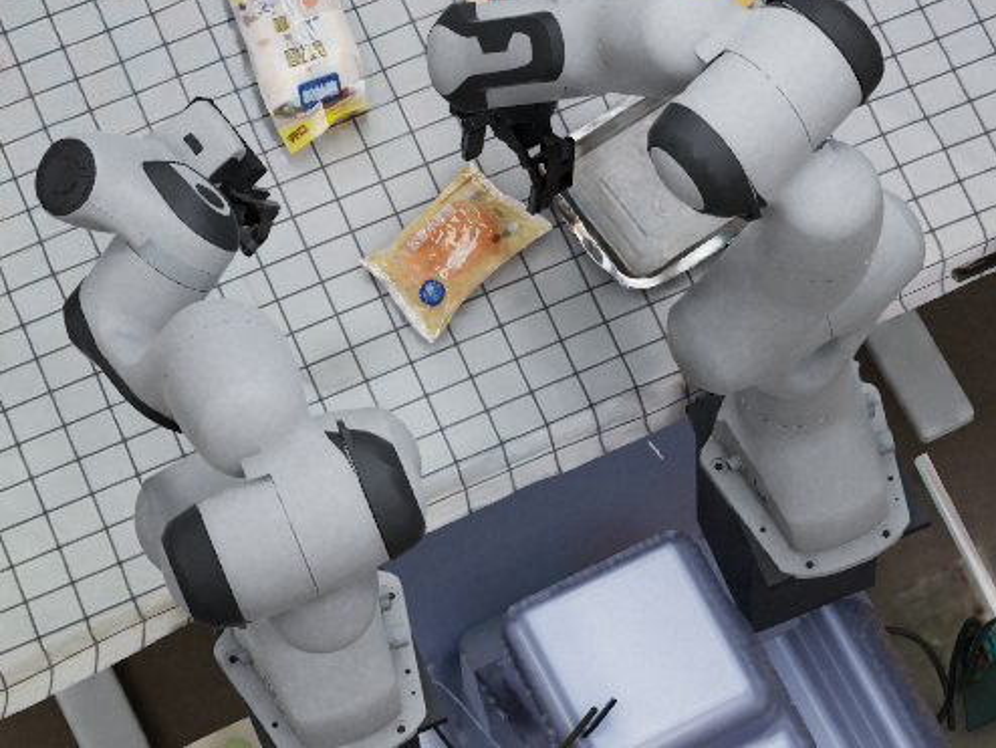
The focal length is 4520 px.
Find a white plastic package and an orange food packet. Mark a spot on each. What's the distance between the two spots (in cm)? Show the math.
White plastic package: at (287, 29), depth: about 448.4 cm
Orange food packet: at (460, 216), depth: about 443.5 cm
Difference across the image: about 25.6 cm
Depth difference = 448.4 - 443.5 = 4.9 cm
Straight-line distance = sqrt(difference across the image^2 + depth difference^2) = sqrt(25.6^2 + 4.9^2) = 26.1 cm
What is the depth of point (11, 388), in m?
4.395
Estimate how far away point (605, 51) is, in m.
3.859
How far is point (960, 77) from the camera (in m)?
4.543
